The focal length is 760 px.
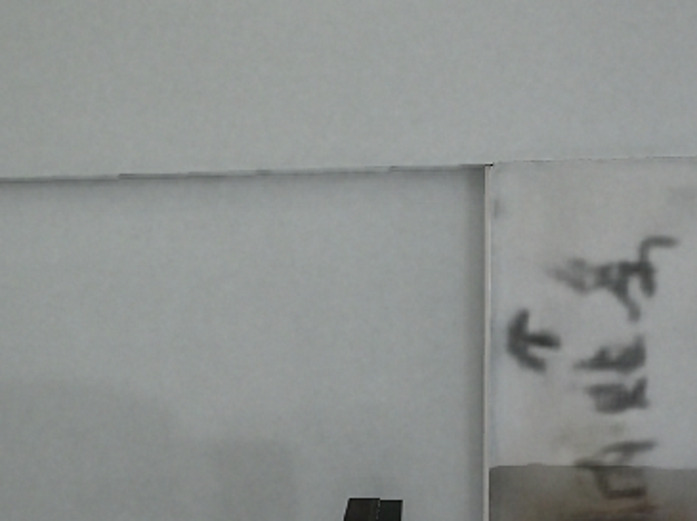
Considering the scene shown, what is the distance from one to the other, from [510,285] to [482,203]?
0.064 ft

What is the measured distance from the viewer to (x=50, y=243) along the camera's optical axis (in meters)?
0.169

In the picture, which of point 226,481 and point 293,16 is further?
point 226,481

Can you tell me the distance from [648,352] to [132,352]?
118mm

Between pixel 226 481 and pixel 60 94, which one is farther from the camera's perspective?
pixel 226 481

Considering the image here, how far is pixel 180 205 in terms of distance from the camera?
169 mm

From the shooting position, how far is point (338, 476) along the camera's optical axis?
0.181 metres

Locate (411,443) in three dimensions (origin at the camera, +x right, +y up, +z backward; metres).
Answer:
(0.015, -0.044, -0.180)

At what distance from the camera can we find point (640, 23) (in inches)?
6.36

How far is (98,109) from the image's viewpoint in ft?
0.526

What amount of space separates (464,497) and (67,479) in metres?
0.094

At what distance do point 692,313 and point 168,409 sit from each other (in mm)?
122

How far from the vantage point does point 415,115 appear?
0.163 meters

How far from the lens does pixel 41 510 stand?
7.04 inches

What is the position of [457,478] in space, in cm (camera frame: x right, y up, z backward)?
(2.6, -5.3, -18.2)

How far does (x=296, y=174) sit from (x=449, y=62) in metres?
0.040

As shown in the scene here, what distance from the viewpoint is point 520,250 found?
0.550 ft

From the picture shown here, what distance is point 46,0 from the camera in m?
0.157

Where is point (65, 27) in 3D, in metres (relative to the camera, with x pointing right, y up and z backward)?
(-0.056, 0.046, -0.158)

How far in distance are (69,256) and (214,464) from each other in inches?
2.27
